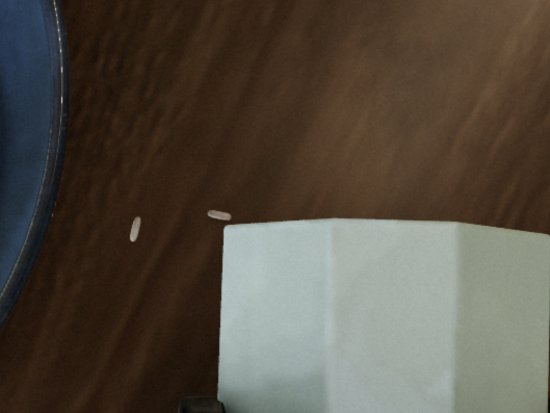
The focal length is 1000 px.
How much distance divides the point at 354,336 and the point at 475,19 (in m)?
0.146

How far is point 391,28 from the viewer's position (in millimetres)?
264

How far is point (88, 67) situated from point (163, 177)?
3.6 cm

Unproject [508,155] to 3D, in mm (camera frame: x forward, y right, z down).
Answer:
(262, 59, -13)

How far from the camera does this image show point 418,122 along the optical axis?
0.861ft

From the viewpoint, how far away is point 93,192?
0.261m

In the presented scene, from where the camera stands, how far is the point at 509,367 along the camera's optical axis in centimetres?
14.9

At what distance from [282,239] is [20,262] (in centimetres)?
6.7

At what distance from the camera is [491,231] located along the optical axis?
147mm

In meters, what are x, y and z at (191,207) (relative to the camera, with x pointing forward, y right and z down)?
(0.261, -0.022, 0.000)

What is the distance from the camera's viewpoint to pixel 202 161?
262 mm

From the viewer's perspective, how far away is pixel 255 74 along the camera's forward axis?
0.263m

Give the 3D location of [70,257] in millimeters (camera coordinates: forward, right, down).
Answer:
(260, -54, 13)

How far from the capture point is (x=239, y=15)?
0.868 feet

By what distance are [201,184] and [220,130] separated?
0.015 meters

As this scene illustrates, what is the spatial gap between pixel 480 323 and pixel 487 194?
0.120m

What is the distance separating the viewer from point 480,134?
10.32 inches

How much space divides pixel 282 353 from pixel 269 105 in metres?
0.125
